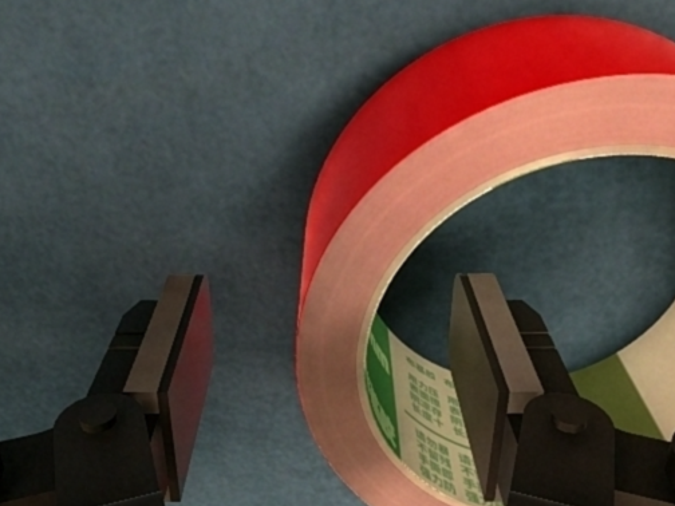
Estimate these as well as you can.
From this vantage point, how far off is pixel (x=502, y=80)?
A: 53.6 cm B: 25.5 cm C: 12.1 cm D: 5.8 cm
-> C: 12.1 cm
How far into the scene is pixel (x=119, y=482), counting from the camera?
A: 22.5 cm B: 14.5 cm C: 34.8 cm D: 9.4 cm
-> D: 9.4 cm
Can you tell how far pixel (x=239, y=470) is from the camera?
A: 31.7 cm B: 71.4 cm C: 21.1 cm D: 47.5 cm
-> C: 21.1 cm
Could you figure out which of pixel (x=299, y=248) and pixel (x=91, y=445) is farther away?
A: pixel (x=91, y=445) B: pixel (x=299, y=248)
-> B: pixel (x=299, y=248)
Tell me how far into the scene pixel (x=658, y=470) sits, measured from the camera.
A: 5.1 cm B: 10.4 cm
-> B: 10.4 cm
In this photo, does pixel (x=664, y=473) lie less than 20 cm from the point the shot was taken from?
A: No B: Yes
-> B: Yes
